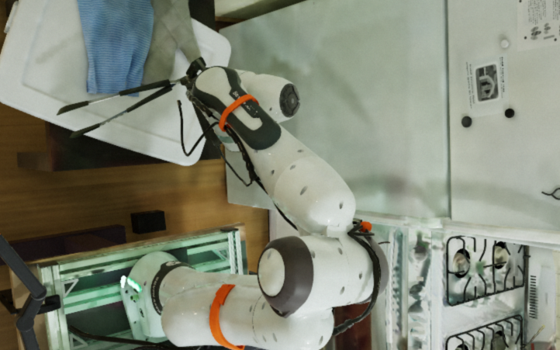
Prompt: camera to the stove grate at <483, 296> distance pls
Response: Approximately 1.92 meters.

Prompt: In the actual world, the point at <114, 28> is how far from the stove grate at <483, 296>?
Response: Approximately 1.47 meters.

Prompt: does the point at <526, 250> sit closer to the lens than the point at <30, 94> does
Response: No.

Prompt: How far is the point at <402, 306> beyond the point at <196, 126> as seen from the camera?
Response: Approximately 0.29 meters.

